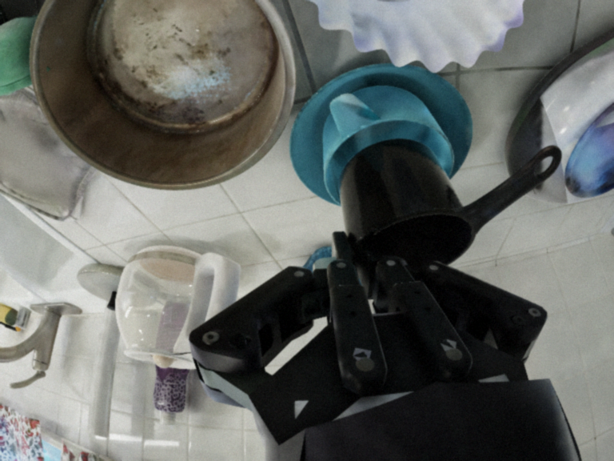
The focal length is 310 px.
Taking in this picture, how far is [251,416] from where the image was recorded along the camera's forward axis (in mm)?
428

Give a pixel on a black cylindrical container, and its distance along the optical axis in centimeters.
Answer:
(388, 178), 15.4 centimeters

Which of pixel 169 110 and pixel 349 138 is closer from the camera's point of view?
pixel 169 110

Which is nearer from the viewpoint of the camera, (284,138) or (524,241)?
(284,138)

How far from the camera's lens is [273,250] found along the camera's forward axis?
0.390m

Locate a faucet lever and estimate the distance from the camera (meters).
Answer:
[42, 368], 0.513 meters

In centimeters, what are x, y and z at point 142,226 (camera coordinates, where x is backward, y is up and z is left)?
(-33.5, 0.5, 19.9)

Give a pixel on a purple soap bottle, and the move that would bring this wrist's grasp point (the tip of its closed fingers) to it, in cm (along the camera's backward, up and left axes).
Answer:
[165, 382], offset (-25.8, -24.4, 26.2)

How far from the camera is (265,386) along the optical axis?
7.4cm

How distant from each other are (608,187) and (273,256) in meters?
0.425

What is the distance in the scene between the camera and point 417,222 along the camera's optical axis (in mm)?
210

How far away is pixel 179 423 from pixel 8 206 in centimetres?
64.2

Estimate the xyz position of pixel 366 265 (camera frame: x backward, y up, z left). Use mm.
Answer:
(-144, -17, -28)

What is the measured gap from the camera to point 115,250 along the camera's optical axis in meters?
0.381

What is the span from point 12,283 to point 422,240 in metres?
1.116

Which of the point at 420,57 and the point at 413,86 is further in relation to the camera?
the point at 413,86

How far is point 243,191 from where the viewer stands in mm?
296

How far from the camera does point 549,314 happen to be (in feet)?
1.237

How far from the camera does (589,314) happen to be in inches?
13.62

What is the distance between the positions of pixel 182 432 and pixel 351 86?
575mm
